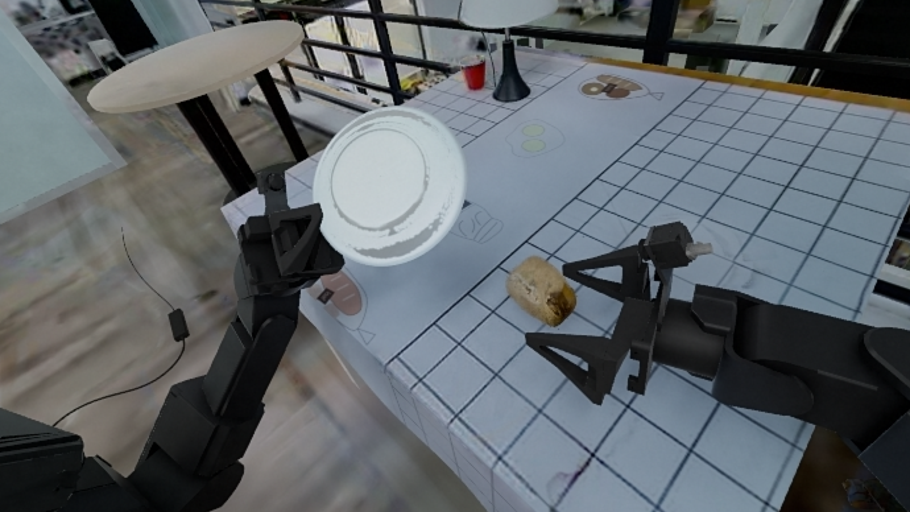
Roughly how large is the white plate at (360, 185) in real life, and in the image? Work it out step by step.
True size ≈ 15.4 cm
Edge pixels: (331, 244), (448, 127)
Apparent size = sqrt((448 - 331)^2 + (244 - 127)^2) = 165 px
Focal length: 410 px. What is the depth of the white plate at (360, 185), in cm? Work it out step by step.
Depth = focal length * true size / apparent size = 410 * 15.4 / 165 = 38.3 cm
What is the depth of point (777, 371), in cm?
28.4
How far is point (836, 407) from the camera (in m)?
0.276
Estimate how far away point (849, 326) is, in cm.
29.0
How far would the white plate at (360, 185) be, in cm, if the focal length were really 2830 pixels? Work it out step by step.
Depth = focal length * true size / apparent size = 2830 * 15.4 / 165 = 264.1 cm
